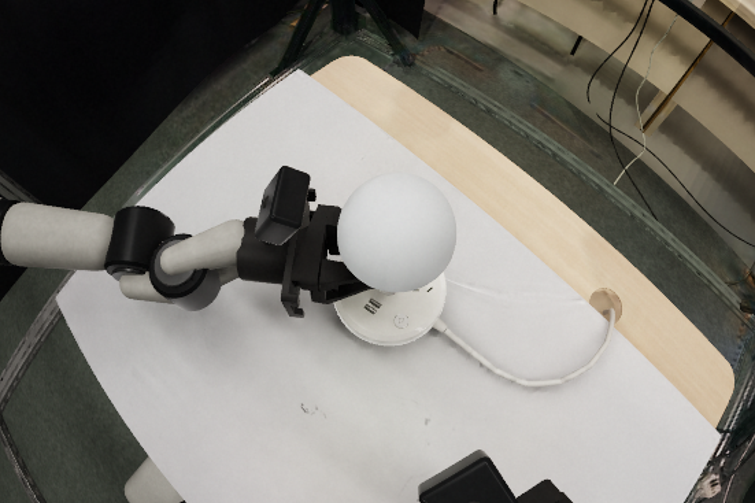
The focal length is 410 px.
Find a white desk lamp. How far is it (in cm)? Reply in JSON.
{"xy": [388, 214], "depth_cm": 25.1}
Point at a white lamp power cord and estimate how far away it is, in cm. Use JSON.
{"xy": [487, 365], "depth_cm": 42.8}
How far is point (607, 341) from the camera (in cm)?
42.9
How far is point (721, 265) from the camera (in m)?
1.24
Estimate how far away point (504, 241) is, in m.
0.48
